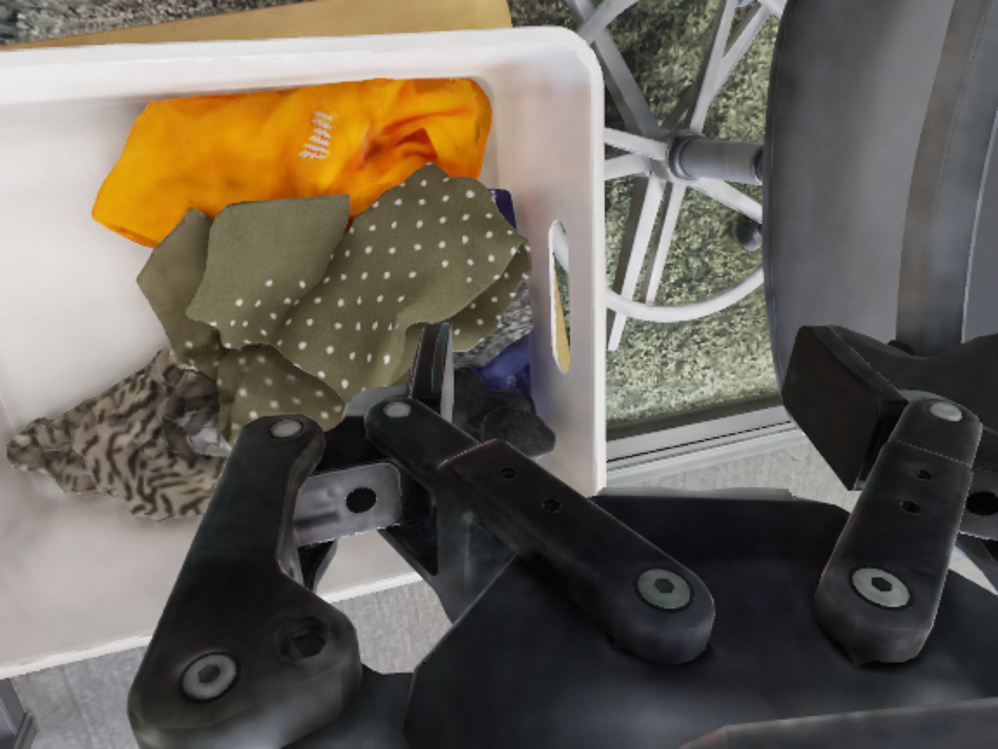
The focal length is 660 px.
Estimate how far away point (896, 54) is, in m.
0.479
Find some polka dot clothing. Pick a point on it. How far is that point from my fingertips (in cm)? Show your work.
Where the fingertips would meet: at (613, 337), depth ≈ 17.3 cm
Polka dot clothing: at (271, 290), depth ≈ 38.9 cm
Ahead = object depth - fingertip depth = 38.9 - 17.3 = 21.6 cm
Right of the fingertips ≈ -16.0 cm
Down from the fingertips ≈ -4.0 cm
Distance = sqrt(ahead^2 + right^2 + down^2) = sqrt(21.6^2 + (-16.0)^2 + (-4.0)^2) = 27.2 cm
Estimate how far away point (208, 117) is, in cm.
37.8
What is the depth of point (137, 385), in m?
0.432
